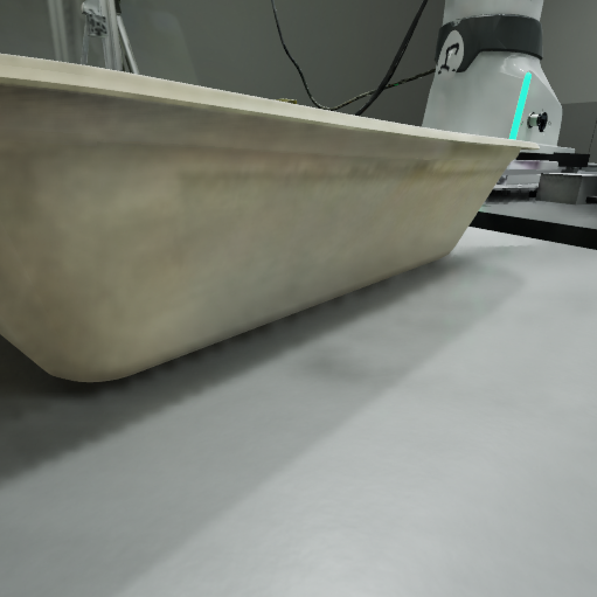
depth of the beige tray located at (139,171)	6 centimetres
sensor-to-surface at (89,328) distance	7 centimetres
depth of the surface at (341,166)	9 centimetres
the surface at (344,285) z distance from camera	13 centimetres
the surface at (557,111) depth from viewpoint	57 centimetres
the surface at (146,333) z-depth	8 centimetres
